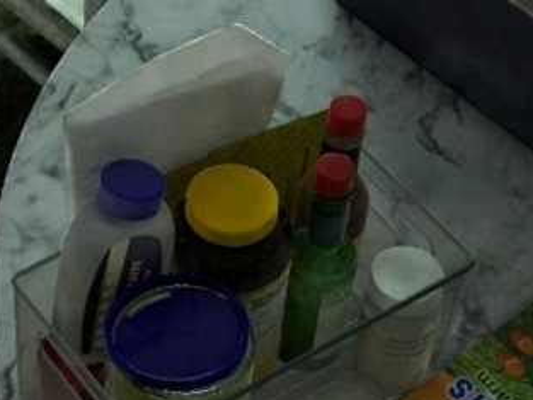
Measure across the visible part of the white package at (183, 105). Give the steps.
True size: about 15.1 cm
Edges: (65, 164), (289, 54)
Apparent size = sqrt((289 - 65)^2 + (164 - 54)^2) = 250 px
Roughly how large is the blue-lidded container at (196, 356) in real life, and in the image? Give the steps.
True size: about 8.5 cm
Edges: (104, 331), (250, 331)
Apparent size = 250 - 104 = 146 px
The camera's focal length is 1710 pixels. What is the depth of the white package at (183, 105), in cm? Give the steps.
Distance from the camera = focal length * true size / apparent size = 1710 * 15.1 / 250 = 103.3 cm
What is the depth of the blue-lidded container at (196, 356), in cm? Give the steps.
Distance from the camera = focal length * true size / apparent size = 1710 * 8.5 / 146 = 99.6 cm
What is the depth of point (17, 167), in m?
1.258
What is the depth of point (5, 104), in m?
2.336
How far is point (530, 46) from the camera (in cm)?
123.2
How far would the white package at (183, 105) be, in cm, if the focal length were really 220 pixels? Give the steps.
Distance from the camera = focal length * true size / apparent size = 220 * 15.1 / 250 = 13.3 cm
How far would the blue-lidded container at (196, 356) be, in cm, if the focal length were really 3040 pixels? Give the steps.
Distance from the camera = focal length * true size / apparent size = 3040 * 8.5 / 146 = 177.0 cm
